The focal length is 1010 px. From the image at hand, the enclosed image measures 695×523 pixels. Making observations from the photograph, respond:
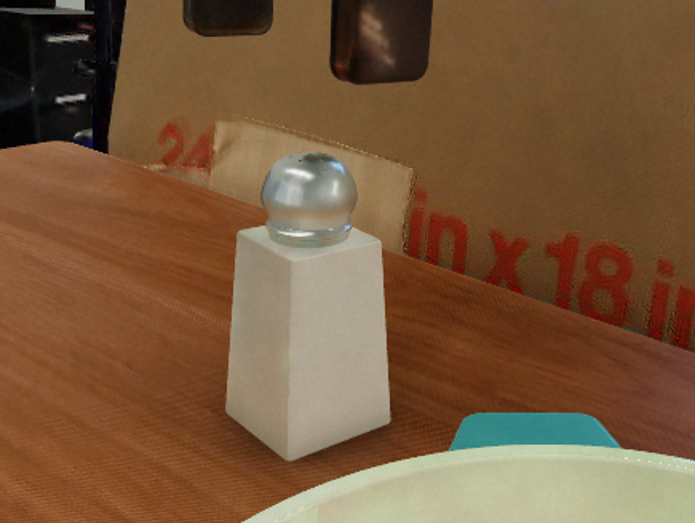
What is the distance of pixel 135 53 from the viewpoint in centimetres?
59.0

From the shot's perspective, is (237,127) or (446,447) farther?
(237,127)

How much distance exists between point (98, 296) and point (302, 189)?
0.489 ft

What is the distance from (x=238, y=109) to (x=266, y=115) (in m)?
0.020

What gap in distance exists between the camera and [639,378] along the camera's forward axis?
0.325 metres

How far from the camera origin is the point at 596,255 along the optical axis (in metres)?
0.400

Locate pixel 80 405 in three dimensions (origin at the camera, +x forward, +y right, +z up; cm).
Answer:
(31.5, -7.5, -4.1)

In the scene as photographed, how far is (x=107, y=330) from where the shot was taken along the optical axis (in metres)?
0.364

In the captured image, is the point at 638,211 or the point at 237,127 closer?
the point at 638,211

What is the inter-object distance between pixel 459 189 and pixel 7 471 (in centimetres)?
22.5

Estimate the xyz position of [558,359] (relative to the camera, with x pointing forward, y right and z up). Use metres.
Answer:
(0.339, 0.072, -0.033)

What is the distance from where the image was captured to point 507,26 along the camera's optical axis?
1.374 ft

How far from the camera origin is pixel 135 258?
1.408 ft

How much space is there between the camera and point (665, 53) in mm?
371

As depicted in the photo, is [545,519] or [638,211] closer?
[545,519]

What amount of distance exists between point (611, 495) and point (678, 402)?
6.01 inches

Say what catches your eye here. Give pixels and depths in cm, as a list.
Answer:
- white container [283,379]: 27.8 cm

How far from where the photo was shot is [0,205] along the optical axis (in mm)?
493
